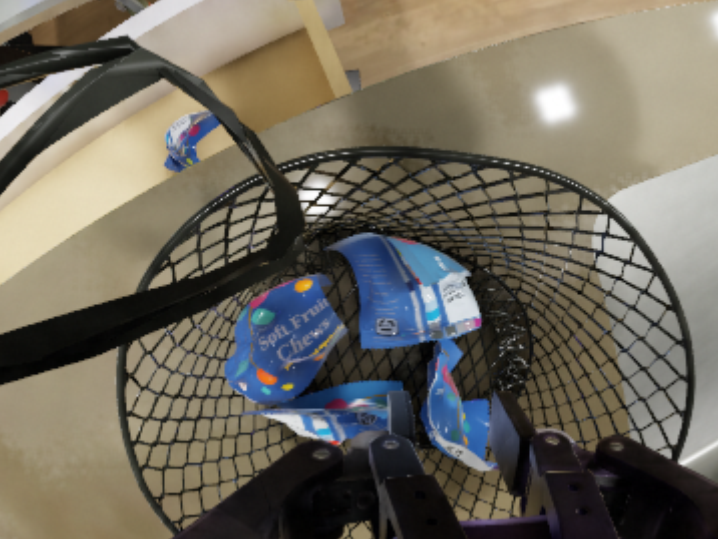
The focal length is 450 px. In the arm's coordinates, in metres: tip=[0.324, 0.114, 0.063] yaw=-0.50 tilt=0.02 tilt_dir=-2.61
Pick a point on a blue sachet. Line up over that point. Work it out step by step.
Blue sachet: at (456, 435)
Going straight down, the gripper lands at: (439, 383)
Error right in the picture ≈ 0.010 m
Error up in the picture ≈ -0.026 m
Picture right, in the arm's axes = (cos(yaw), sin(yaw)) = (cos(-0.50), sin(-0.50)) = (0.878, -0.479)
Picture up, in the arm's axes = (-sin(yaw), cos(yaw)) = (0.479, 0.878)
Move = error right * picture right + error up * picture up = 0.010 * (0.878, -0.479) + (-0.026) * (0.479, 0.878) = (-0.004, -0.028) m
Target = tip + move = (0.324, 0.114) + (-0.004, -0.028) = (0.320, 0.086) m
Length of the move = sqrt((-0.004)^2 + (-0.028)^2) = 0.028 m
Lined up before moving (within 0.02 m)? 0.028 >= 0.02, so no
